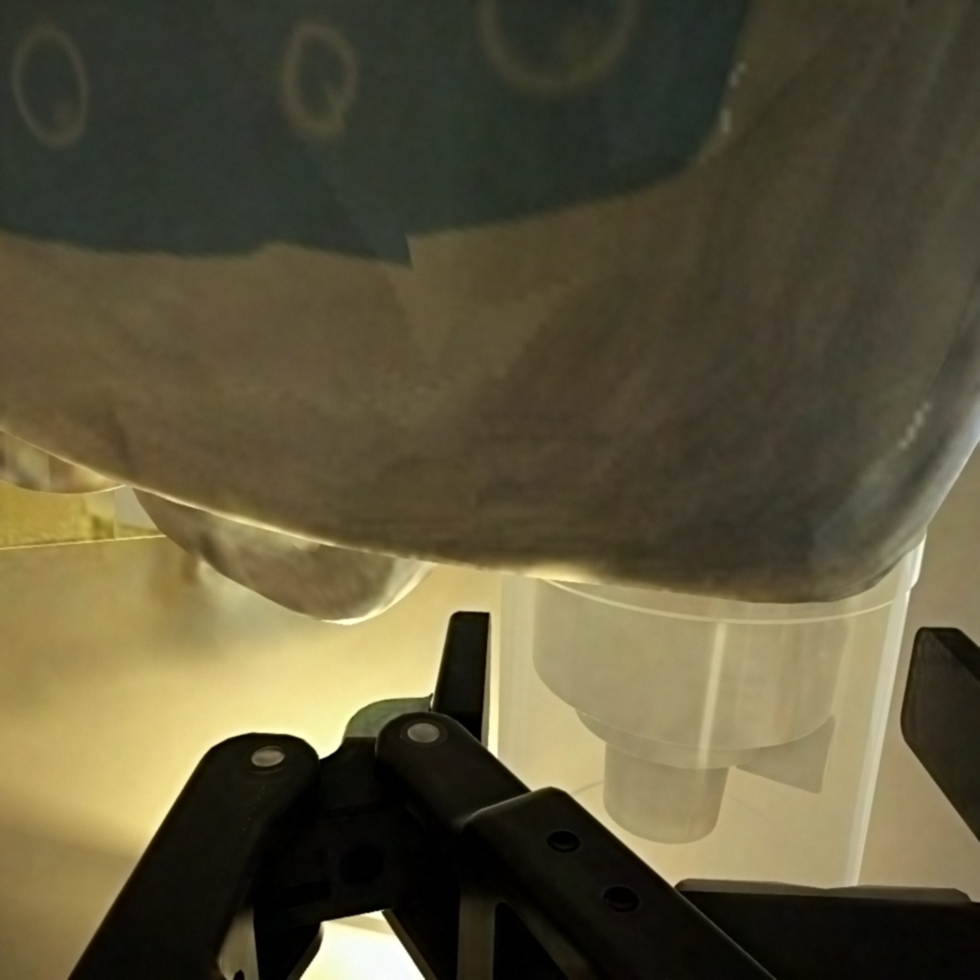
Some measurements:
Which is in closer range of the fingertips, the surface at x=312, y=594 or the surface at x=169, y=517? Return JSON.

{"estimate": "surface at x=312, y=594"}

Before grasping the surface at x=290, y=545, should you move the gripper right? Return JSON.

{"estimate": false}

